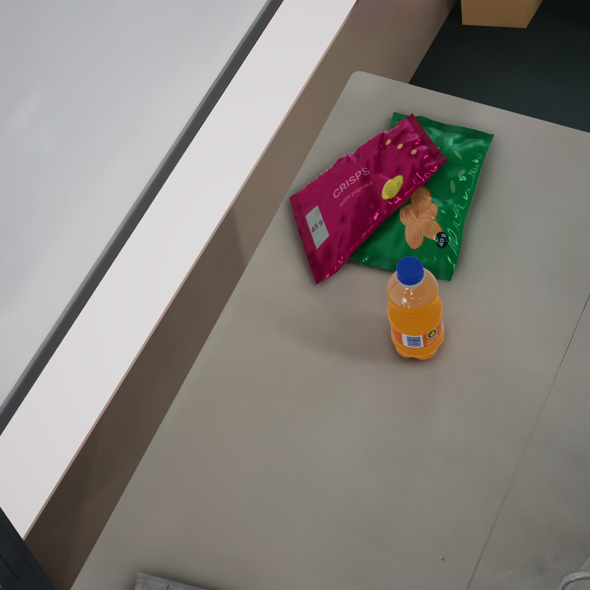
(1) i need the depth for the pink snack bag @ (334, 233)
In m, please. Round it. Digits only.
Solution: 1.9
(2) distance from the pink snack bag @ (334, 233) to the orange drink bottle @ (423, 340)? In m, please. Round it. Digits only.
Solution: 0.2
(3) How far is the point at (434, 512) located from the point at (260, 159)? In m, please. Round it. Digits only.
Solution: 0.9
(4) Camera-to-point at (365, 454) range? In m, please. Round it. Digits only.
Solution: 1.8
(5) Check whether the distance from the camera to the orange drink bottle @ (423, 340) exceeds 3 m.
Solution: No.
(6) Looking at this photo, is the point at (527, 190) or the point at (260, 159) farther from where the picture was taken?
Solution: point at (260, 159)
